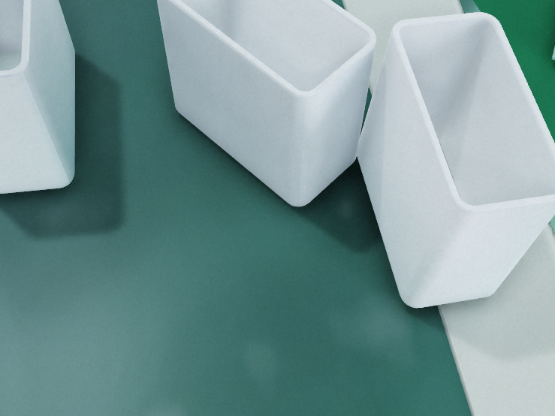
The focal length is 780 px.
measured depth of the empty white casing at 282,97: 201 millimetres.
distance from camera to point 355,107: 221 millimetres.
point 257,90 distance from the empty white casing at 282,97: 10 millimetres.
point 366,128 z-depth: 235 millimetres.
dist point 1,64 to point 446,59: 149 millimetres.
